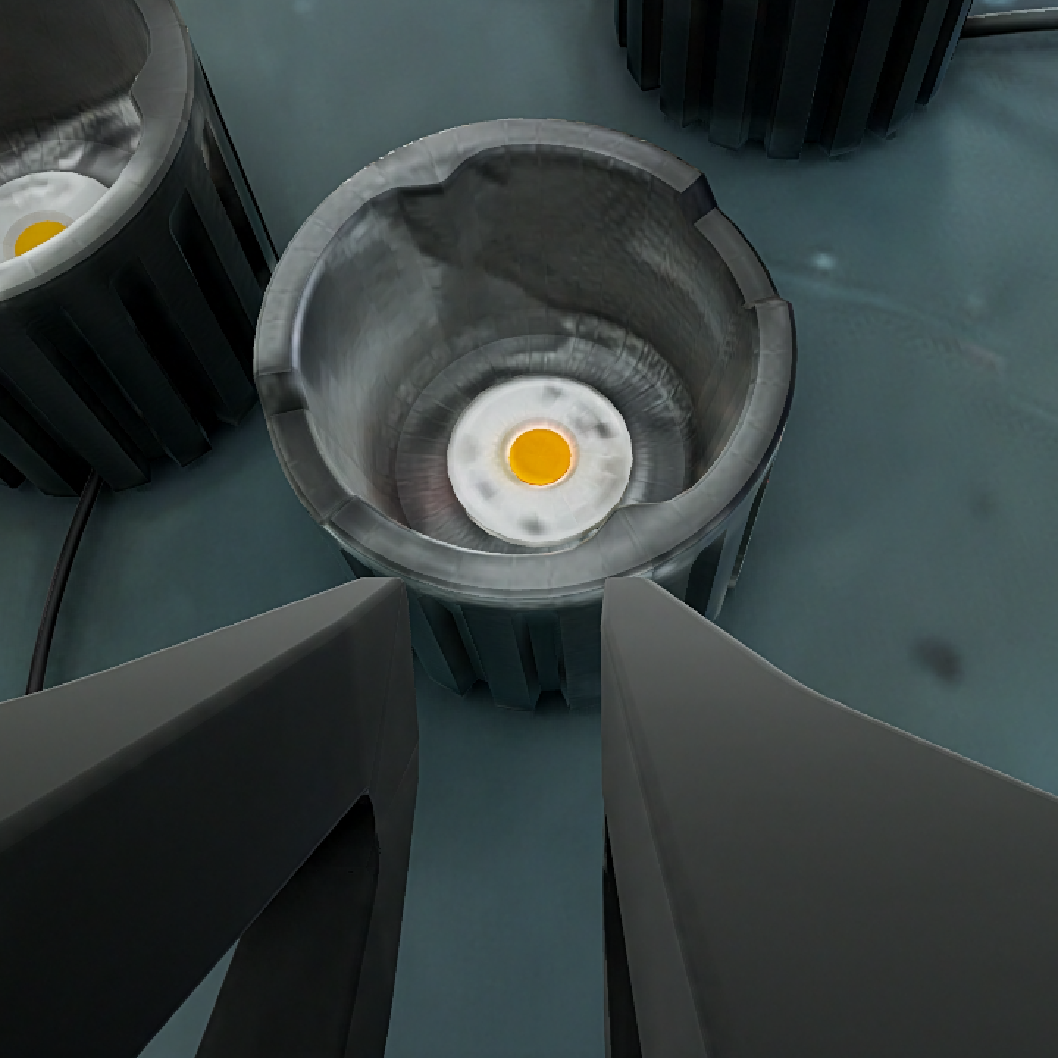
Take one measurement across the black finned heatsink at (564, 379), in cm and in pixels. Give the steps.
True size ≈ 6.1 cm
Edges: (324, 541), (756, 251)
Size in pixels = √((756 - 324)² + (541 - 251)²) = 520 px
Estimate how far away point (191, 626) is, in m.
0.194
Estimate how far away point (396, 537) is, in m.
0.140
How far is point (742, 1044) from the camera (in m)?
0.021
